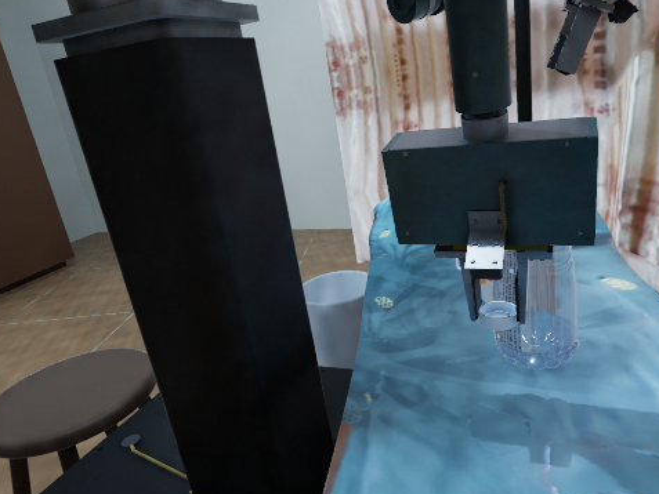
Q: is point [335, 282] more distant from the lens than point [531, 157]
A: Yes
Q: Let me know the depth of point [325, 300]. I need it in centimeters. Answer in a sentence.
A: I'd say 128.2 cm.
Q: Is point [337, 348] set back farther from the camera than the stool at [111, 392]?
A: Yes
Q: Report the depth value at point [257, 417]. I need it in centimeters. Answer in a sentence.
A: I'd estimate 53.4 cm.
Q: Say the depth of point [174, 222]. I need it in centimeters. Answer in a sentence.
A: Its depth is about 48.0 cm.
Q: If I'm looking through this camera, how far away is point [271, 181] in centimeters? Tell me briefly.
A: Somewhere near 54.7 cm.
